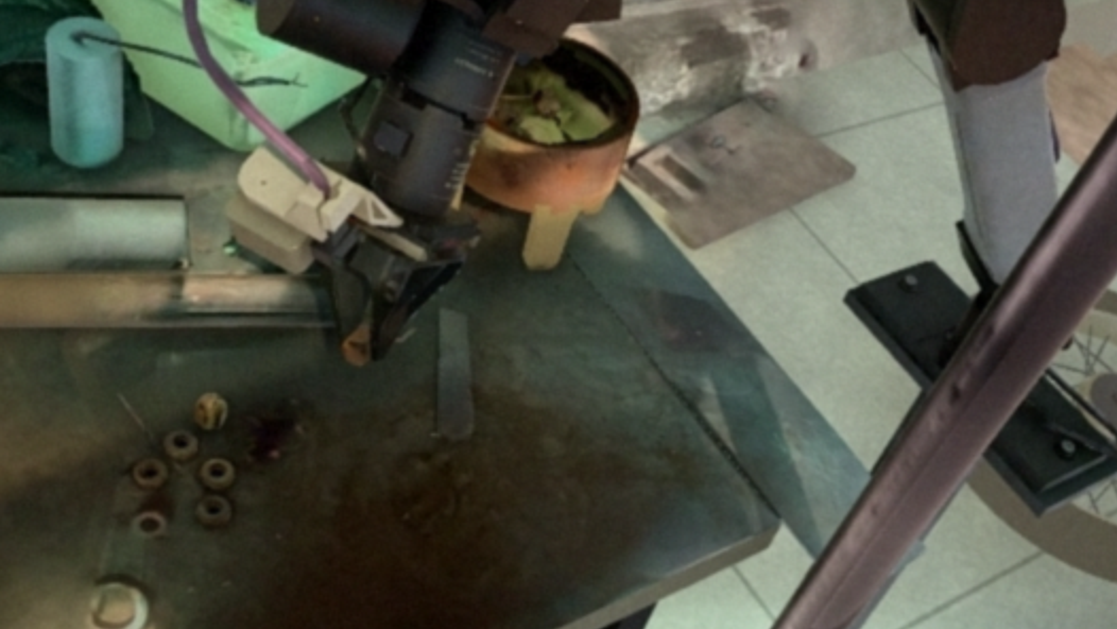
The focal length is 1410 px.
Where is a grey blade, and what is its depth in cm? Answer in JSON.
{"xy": [459, 421], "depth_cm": 92.9}
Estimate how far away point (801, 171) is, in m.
2.556
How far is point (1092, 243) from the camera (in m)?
0.620
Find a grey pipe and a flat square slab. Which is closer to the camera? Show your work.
Grey pipe: pixel (79, 249), depth ~ 90.5 cm
Flat square slab: pixel (718, 171), depth ~ 249.4 cm
Comparison: 90.5 < 249.4
Closer to the camera: grey pipe
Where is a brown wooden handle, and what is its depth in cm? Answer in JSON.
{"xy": [198, 294], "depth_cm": 90.6}
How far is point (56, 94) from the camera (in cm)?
96.0
